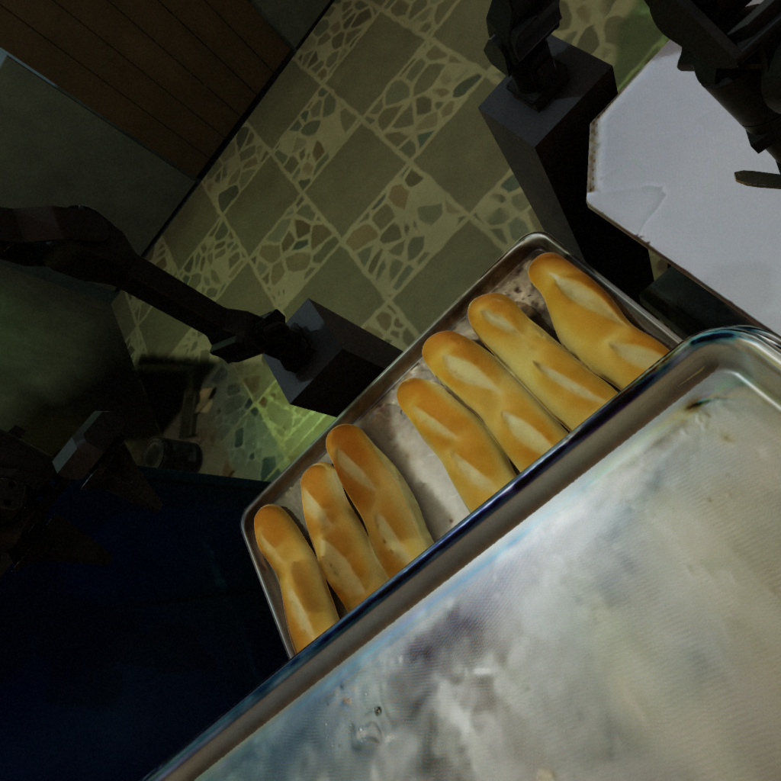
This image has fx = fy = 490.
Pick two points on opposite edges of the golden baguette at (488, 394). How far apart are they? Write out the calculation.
True size ≈ 6.8 cm
Edges: (471, 410), (511, 374)
Size in the image = sqrt((511 - 471)^2 + (410 - 374)^2) = 54 px
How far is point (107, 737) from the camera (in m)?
0.54
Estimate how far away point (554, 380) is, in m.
0.56
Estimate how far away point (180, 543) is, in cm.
82.7
